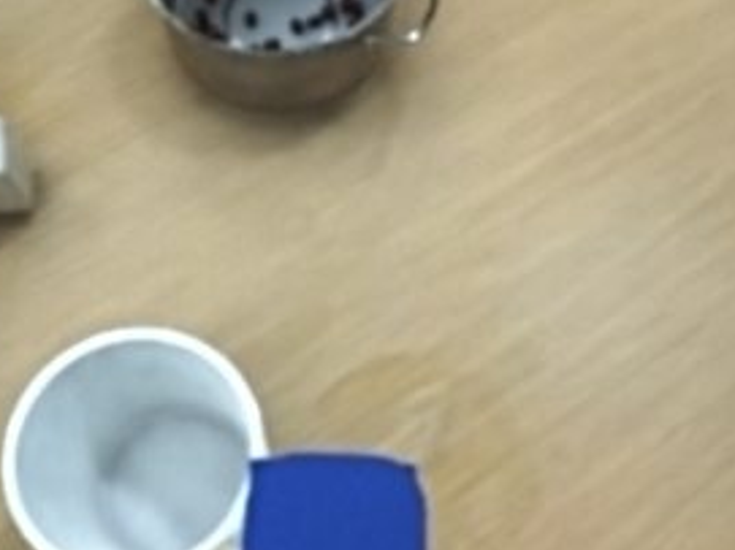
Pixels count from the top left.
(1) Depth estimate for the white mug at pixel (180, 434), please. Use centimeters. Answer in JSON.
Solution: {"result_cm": 33.1}
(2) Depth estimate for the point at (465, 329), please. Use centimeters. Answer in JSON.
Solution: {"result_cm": 36.0}
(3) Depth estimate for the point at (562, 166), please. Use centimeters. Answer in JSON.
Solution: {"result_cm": 39.3}
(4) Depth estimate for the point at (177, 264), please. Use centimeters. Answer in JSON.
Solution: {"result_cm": 36.6}
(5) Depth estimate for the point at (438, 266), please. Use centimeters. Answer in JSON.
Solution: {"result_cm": 37.1}
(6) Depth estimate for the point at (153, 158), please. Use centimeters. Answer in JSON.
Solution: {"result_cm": 38.6}
